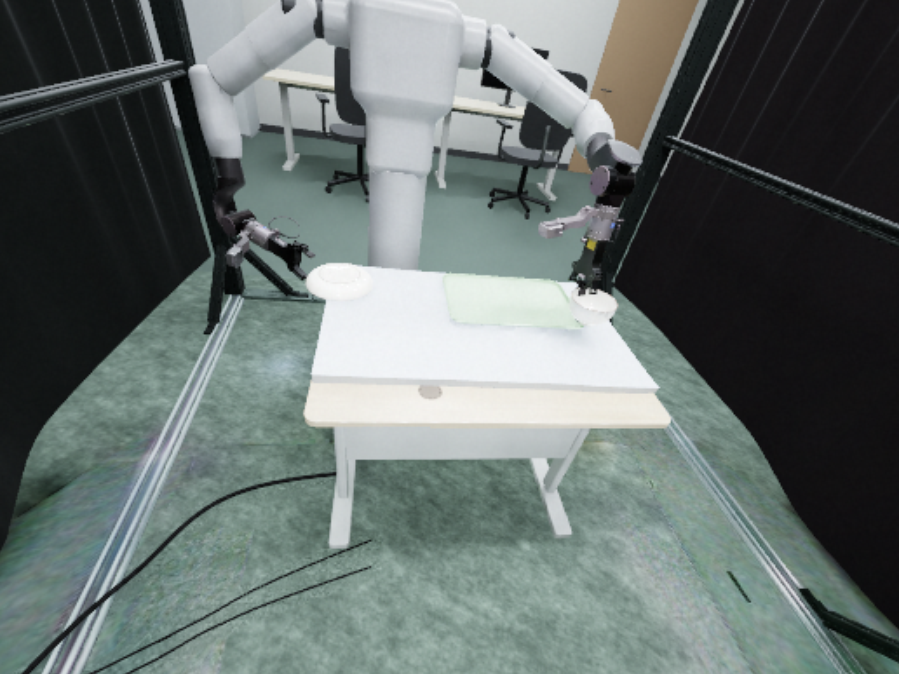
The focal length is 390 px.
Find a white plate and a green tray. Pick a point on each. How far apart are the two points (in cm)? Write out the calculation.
White plate: pixel (340, 281), depth ≈ 103.4 cm
Green tray: pixel (471, 309), depth ≈ 107.4 cm
Offset in the image plane ≈ 35.2 cm
Depth offset = 107.4 - 103.4 = 4.0 cm
Total distance = √(offset in the image plane² + depth offset²) = √(35.2² + 4.0²) = 35.4 cm
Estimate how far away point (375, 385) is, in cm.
83.3
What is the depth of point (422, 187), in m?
1.157
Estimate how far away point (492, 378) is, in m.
0.872
